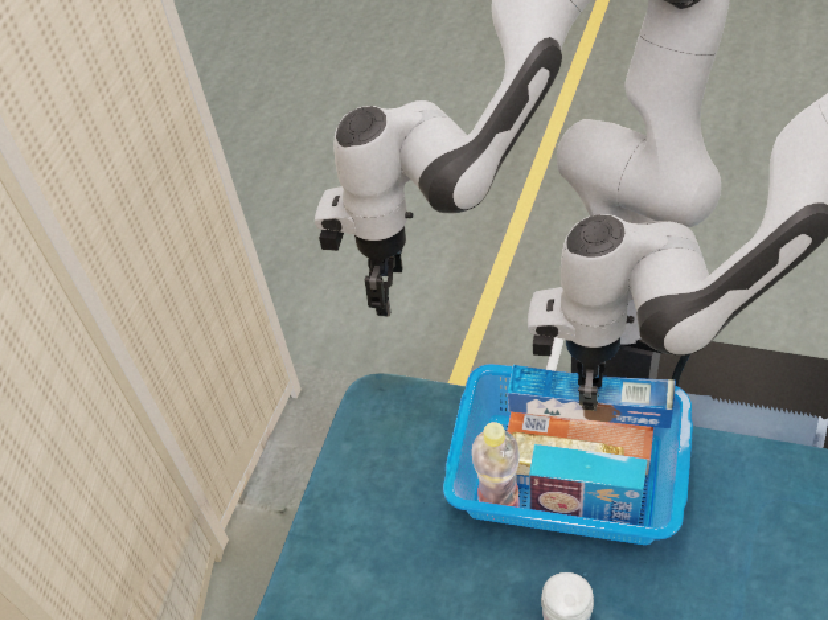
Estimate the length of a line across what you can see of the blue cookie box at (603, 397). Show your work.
Physical span ≈ 24.0 cm
Edges: (508, 388), (673, 404)
Apparent span = √((673 - 508)² + (404 - 388)²) = 166 px
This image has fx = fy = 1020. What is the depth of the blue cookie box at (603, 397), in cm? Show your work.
Distance from the camera = focal length · physical span / apparent span = 1020 · 24.0 / 166 = 147.5 cm
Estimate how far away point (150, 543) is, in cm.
204.5
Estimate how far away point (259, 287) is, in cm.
237.2
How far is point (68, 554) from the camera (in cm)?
169.7
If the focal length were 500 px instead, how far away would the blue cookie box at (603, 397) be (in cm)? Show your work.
Distance from the camera = focal length · physical span / apparent span = 500 · 24.0 / 166 = 72.3 cm
